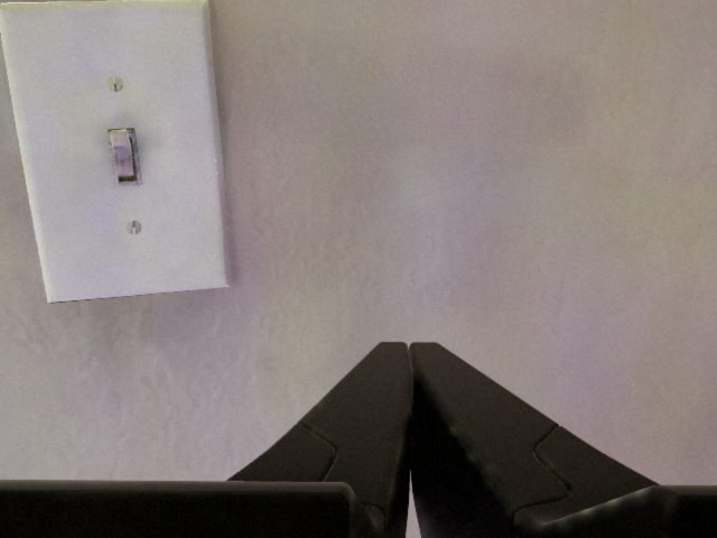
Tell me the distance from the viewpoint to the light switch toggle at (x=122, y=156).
31.3 cm
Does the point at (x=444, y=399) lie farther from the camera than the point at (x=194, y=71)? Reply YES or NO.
NO
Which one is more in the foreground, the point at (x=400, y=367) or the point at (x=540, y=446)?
the point at (x=540, y=446)
